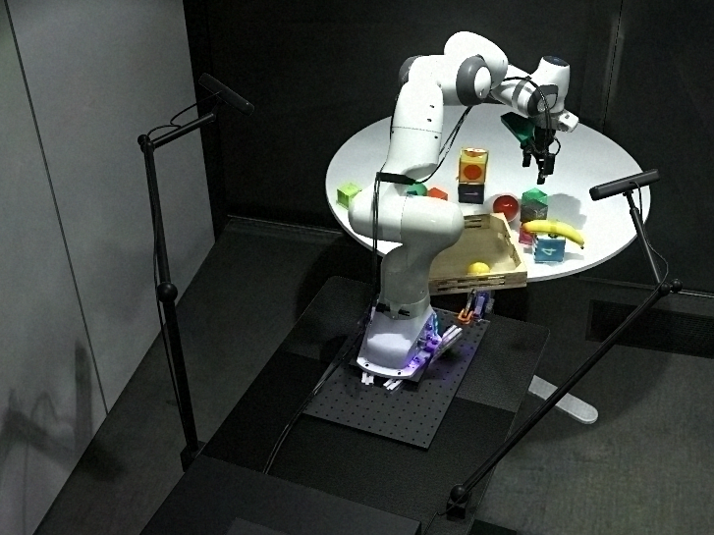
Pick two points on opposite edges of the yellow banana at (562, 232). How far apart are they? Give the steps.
Real size ≈ 15.7 cm
Edge pixels: (528, 221), (583, 239)
Apparent size = √((583 − 528)² + (239 − 221)²) = 58 px
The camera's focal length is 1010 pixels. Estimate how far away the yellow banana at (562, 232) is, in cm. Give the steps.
Depth = focal length × real size / apparent size = 1010 × 15.7 / 58 = 273.4 cm
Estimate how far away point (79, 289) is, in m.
2.98
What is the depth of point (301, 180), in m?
3.98
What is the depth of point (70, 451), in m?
3.06
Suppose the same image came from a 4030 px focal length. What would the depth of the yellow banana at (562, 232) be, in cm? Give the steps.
Depth = focal length × real size / apparent size = 4030 × 15.7 / 58 = 1090.9 cm
